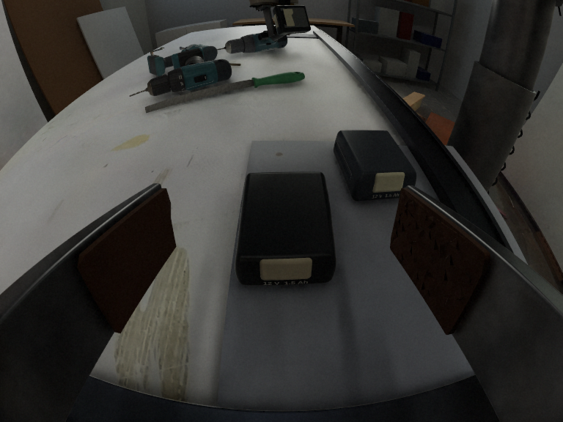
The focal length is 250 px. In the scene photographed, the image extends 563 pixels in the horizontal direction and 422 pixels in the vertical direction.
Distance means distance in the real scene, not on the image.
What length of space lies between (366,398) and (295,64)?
650 millimetres

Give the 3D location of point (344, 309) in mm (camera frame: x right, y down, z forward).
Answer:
(40, 64, 151)

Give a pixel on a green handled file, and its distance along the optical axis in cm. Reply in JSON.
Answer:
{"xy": [265, 80], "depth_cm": 42.3}

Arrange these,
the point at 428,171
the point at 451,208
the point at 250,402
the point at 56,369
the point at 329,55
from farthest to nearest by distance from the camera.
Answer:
the point at 329,55 > the point at 428,171 > the point at 451,208 > the point at 250,402 > the point at 56,369

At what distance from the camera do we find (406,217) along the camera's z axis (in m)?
0.080

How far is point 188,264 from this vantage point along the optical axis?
0.599ft

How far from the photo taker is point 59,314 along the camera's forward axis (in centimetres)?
3.3

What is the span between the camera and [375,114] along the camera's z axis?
360 millimetres

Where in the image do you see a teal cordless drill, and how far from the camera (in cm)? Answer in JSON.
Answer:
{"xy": [187, 76], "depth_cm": 41.1}

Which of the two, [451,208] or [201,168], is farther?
[201,168]

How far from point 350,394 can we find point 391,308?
2.48 inches

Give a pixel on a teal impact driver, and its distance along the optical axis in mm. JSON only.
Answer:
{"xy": [153, 62], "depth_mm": 528}

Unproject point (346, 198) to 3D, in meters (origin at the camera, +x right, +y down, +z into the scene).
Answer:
(0.058, -0.011, 0.220)

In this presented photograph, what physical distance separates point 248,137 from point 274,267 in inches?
8.16

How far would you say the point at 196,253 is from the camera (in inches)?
7.47

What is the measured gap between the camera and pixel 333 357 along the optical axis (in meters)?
0.130

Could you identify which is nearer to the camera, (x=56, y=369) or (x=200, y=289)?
(x=56, y=369)

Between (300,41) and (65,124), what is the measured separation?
2.801 feet

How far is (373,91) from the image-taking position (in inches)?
14.96

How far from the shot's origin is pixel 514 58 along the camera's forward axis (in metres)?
0.262
